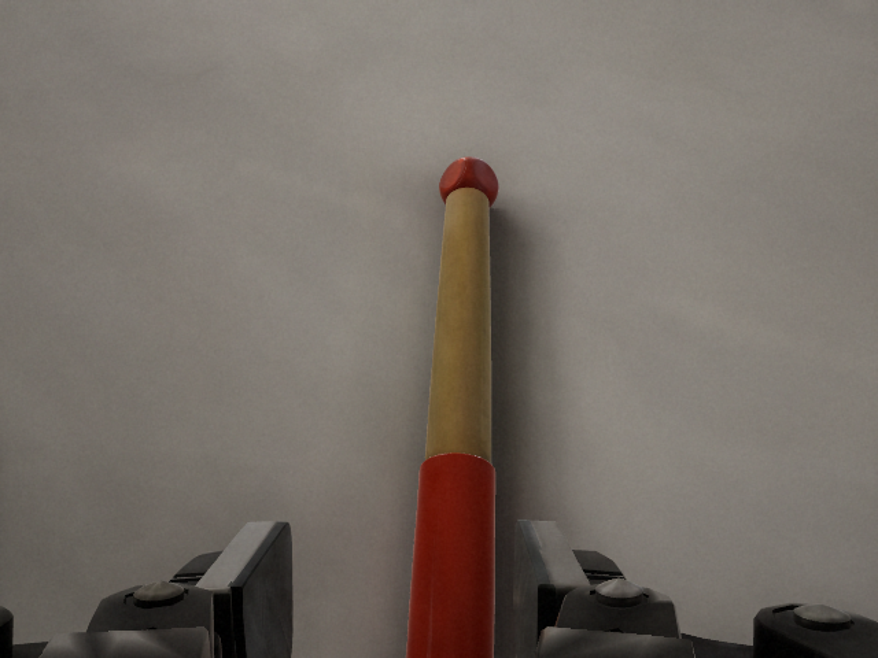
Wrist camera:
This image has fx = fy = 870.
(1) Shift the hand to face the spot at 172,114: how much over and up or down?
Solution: left: 72mm, up: 103mm
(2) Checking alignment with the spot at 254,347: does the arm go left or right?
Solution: left
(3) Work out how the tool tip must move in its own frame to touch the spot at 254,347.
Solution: left: 38mm, up: 37mm, forward: 68mm
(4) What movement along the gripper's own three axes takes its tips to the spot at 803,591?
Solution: right: 77mm, down: 10mm, forward: 31mm
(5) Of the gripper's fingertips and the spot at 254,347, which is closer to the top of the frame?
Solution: the spot at 254,347
